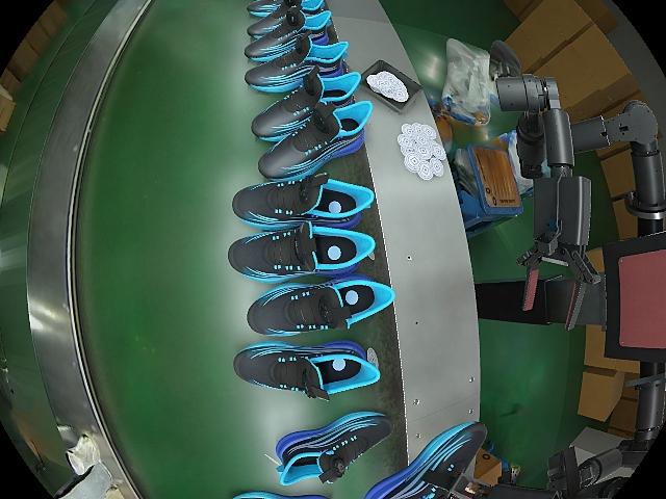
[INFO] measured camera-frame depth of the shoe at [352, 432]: 433 millimetres
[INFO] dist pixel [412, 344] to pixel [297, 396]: 281 millimetres
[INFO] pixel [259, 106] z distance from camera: 557 millimetres
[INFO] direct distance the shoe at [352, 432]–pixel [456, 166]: 1037 millimetres
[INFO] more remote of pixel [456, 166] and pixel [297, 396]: pixel [456, 166]
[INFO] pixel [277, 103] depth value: 504 millimetres
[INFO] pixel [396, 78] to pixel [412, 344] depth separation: 87 millimetres
